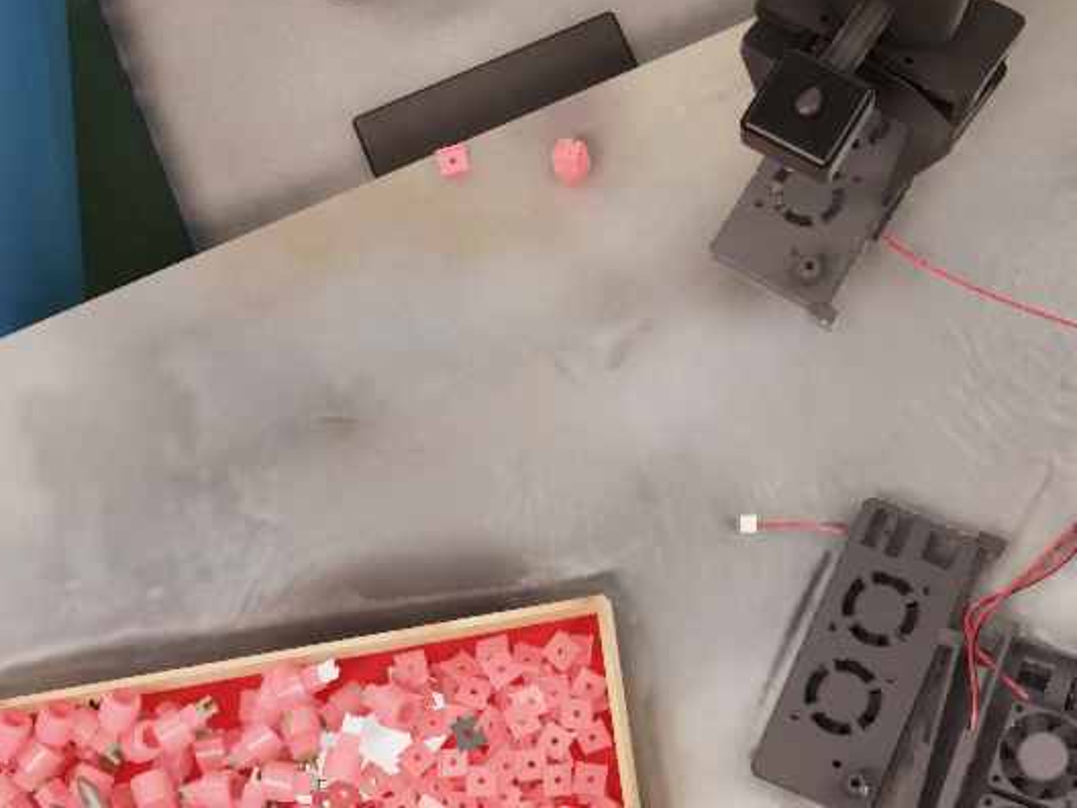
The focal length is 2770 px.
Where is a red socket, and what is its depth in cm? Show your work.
Pixel: (172, 725)
Edge pixels: (159, 740), (214, 703)
Apparent size = √((214 - 159)² + (740 - 703)²) = 66 px
True size ≈ 3.1 cm
Distance = focal length · true size / apparent size = 2770 · 3.1 / 66 = 130.1 cm
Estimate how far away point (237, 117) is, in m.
1.96
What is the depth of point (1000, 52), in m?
1.17
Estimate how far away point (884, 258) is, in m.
1.30
